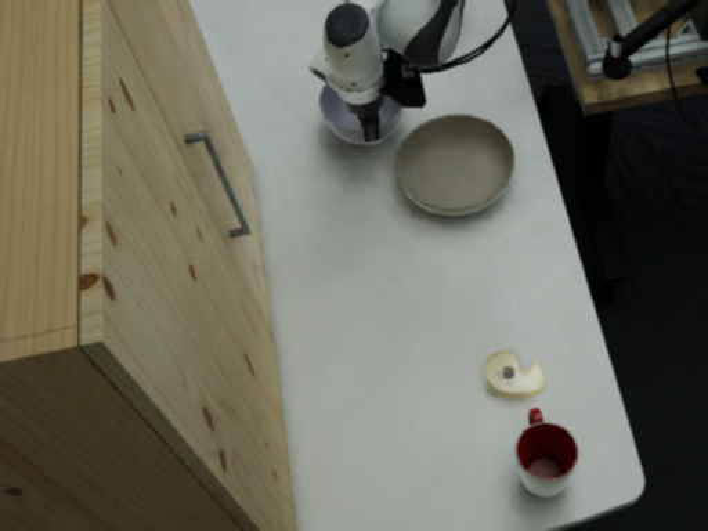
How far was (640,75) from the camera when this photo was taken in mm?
1772

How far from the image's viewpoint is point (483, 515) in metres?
1.425

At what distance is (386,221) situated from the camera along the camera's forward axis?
1728 mm

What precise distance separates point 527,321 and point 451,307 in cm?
13.1

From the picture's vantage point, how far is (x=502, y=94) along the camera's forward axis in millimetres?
1844

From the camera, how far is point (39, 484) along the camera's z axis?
36.92 inches

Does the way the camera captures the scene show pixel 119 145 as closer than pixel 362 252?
Yes

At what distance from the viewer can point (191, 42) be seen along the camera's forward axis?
55.62 inches

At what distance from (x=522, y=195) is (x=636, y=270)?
2.704ft

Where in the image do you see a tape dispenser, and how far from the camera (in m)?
(512, 389), 1.499 m

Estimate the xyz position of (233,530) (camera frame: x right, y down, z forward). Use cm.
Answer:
(-14.8, 32.5, 115.4)

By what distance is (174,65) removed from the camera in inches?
48.87

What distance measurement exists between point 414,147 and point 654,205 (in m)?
0.997

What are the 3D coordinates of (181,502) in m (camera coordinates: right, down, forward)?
(-0.191, 0.263, 1.044)

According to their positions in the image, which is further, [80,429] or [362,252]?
[362,252]

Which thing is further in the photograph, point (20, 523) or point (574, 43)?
point (574, 43)

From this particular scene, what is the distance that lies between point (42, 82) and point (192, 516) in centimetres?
51.9

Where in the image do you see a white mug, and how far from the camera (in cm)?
[551, 459], 144.8 cm

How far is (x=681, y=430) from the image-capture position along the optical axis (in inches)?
85.78

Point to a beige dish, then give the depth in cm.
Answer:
[469, 152], 177.6 cm
